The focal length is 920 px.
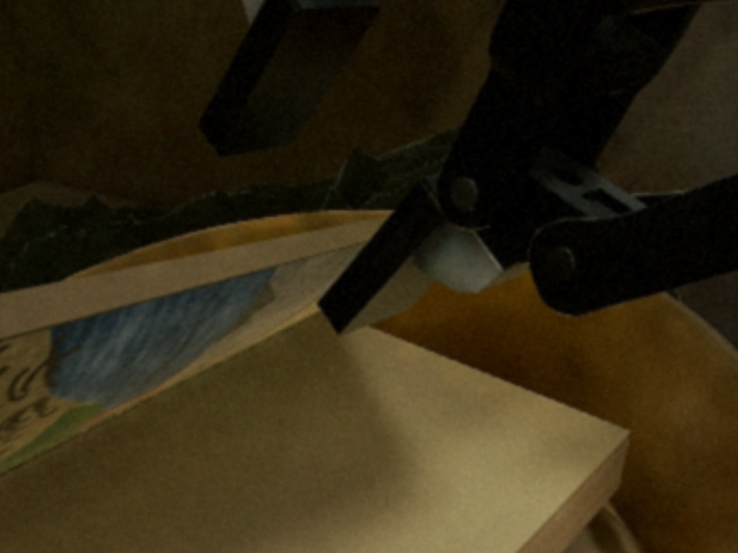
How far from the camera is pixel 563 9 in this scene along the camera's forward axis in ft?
0.390

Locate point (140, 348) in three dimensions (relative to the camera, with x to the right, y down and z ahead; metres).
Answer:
(-0.046, 0.015, 0.187)

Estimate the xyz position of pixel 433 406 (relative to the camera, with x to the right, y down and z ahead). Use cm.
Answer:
(2.1, 4.2, 29.2)

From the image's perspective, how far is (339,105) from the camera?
766 mm

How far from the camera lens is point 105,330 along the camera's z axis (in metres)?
0.171

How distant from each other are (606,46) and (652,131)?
0.550m

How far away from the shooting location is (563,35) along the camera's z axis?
0.392 feet

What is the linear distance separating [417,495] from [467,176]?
133 millimetres

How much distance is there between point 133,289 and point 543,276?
0.247 ft

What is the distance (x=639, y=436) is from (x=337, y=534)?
0.129m

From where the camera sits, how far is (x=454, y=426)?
0.282m

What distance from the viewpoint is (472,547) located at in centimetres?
23.1

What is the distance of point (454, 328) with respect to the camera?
14.23 inches

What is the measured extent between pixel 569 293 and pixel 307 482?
141mm

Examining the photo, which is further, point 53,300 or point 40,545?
point 40,545

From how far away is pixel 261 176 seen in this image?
0.818m

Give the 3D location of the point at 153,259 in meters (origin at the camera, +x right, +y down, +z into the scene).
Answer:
(-0.080, -0.006, 0.347)

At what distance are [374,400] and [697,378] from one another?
102mm

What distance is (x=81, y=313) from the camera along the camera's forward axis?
6.37 inches
